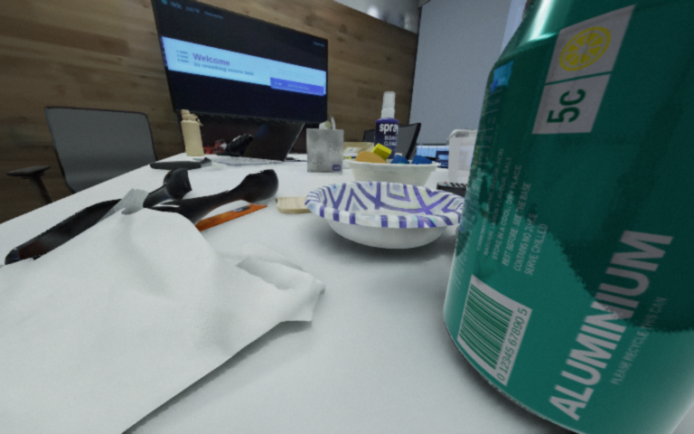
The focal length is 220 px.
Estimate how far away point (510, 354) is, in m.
0.063
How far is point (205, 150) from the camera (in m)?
1.571
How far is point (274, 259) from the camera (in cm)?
14.7
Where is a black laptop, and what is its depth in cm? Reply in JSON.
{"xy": [274, 150], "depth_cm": 101.2}
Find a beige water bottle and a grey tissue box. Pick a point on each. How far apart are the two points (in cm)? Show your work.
Beige water bottle: pixel (193, 149), depth ≈ 129.8 cm
Grey tissue box: pixel (323, 153), depth ≈ 67.4 cm
Gap in the image plane ≈ 87.4 cm
Depth gap = 129.8 - 67.4 = 62.4 cm
Straight-line distance = √(gap in the image plane² + depth gap²) = √(87.4² + 62.4²) = 107.4 cm
